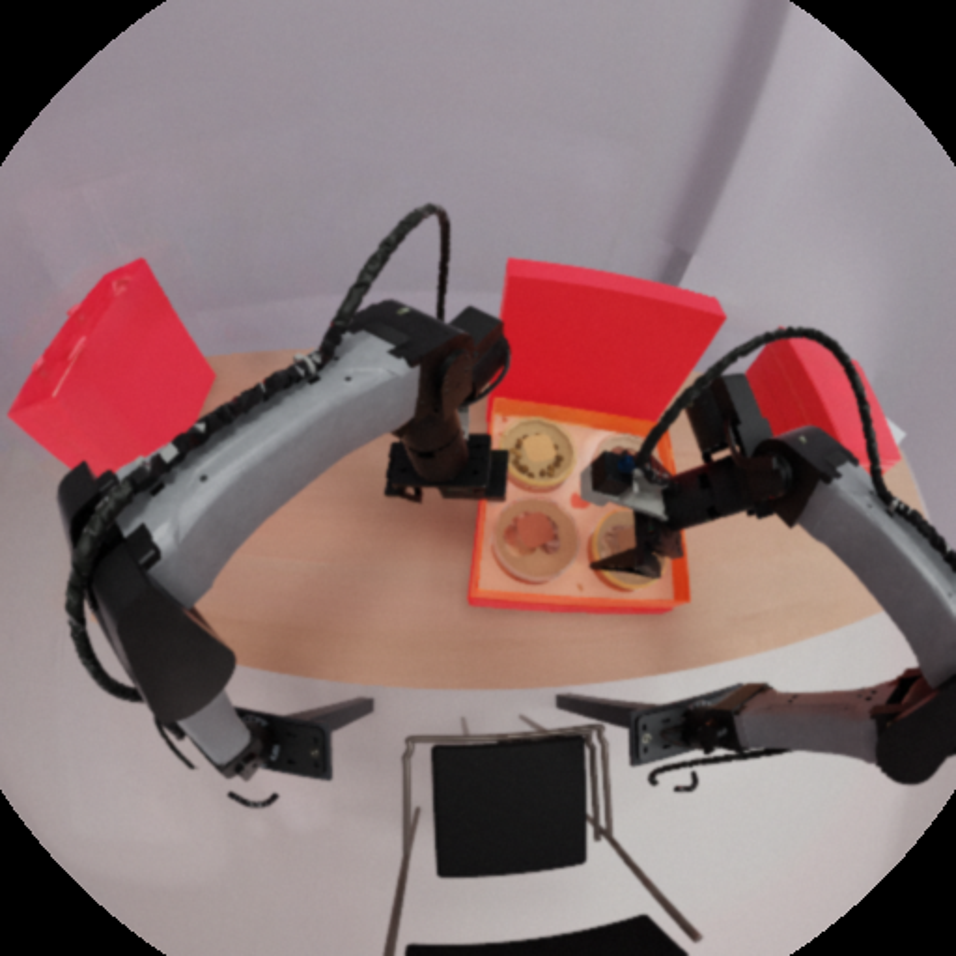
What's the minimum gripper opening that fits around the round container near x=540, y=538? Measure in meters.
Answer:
About 0.114 meters
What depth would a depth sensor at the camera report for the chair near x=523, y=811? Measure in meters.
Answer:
About 0.628 meters
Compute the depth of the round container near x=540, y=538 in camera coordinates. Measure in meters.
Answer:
About 0.481 meters
